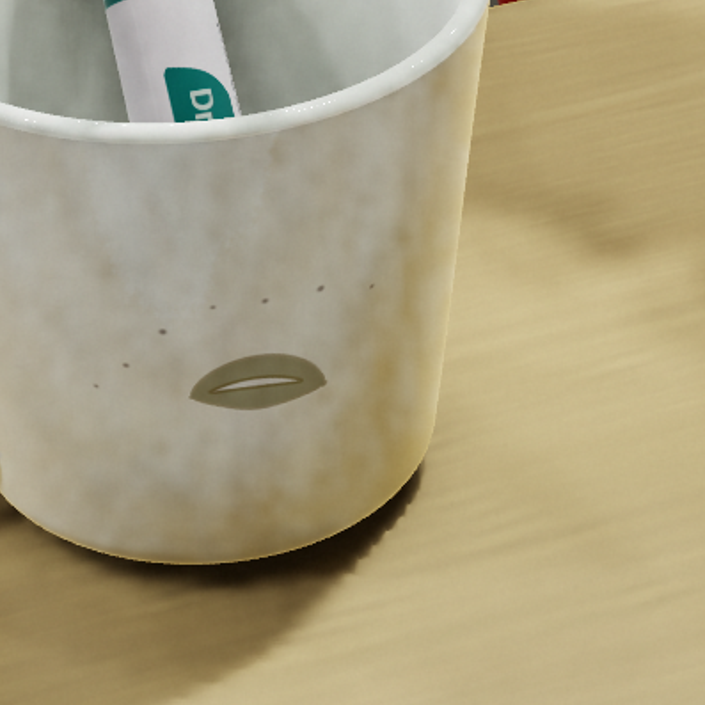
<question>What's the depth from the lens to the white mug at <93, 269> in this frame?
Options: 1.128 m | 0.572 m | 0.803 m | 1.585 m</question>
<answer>0.572 m</answer>
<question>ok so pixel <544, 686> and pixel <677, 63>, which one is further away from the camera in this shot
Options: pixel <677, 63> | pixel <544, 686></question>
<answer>pixel <677, 63></answer>
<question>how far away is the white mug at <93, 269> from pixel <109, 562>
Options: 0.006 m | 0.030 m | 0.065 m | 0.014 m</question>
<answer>0.065 m</answer>
